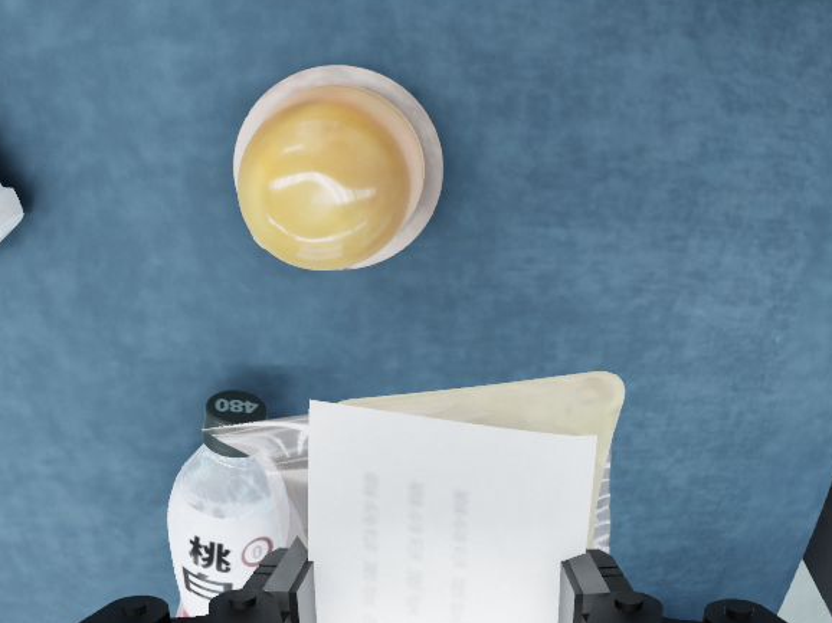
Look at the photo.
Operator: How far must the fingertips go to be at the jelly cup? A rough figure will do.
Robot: 6 inches
